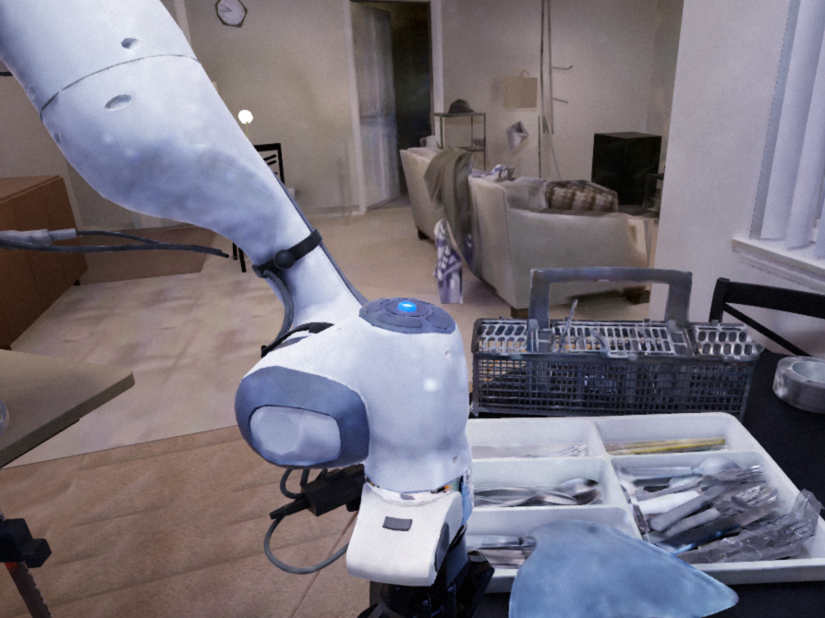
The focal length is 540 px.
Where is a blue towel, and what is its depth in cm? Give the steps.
Location: (568, 597)
Endpoints: (513, 581), (720, 581)
Size in the image = 720 - 513 = 207 px
Actual size: about 21.5 cm
Distance = focal length * actual size / size in the image = 540 * 21.5 / 207 = 56.1 cm
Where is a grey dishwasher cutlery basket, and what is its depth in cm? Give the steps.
Location: (535, 343)
Endpoints: (472, 339), (755, 347)
Size in the image = sqrt((755 - 472)^2 + (347 - 339)^2) = 283 px
Actual size: about 46.7 cm
Distance = focal length * actual size / size in the image = 540 * 46.7 / 283 = 89.1 cm
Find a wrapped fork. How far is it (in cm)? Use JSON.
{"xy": [761, 541], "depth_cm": 62.0}
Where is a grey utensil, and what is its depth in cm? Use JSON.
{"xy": [684, 512], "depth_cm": 66.1}
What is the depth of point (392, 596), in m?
0.450
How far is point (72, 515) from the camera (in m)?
1.711
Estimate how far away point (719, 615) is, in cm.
57.5
